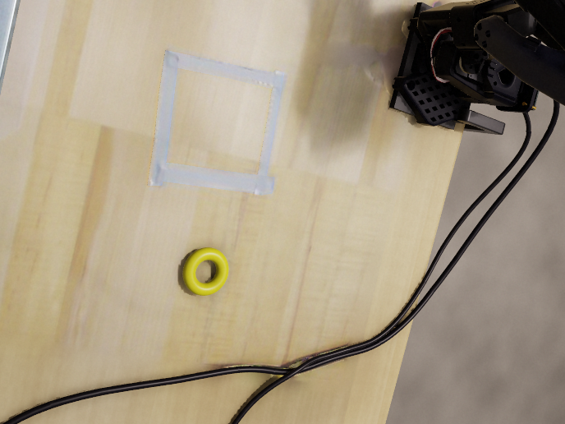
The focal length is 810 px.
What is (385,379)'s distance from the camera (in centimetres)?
79.2

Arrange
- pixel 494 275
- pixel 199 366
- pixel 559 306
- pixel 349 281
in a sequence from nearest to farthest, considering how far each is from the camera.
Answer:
pixel 199 366, pixel 349 281, pixel 494 275, pixel 559 306

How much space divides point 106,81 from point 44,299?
0.548ft

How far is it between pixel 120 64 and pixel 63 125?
6.2cm

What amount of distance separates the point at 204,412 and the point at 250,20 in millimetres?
330

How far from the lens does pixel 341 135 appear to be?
71.8 centimetres

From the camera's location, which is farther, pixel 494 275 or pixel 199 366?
pixel 494 275

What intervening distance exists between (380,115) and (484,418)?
4.996ft

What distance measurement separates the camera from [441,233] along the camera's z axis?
74.06 inches

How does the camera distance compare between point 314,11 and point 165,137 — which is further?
point 314,11

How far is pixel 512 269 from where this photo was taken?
2.027 meters

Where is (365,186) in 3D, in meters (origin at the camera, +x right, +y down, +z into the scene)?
(0.076, -0.023, 0.740)

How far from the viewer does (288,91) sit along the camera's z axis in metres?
0.683

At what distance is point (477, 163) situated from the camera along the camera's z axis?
6.249ft

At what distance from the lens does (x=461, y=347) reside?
197.8 cm

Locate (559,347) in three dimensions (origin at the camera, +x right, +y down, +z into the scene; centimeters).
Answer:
(75.3, 37.0, 217.3)

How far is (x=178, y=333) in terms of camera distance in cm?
66.7
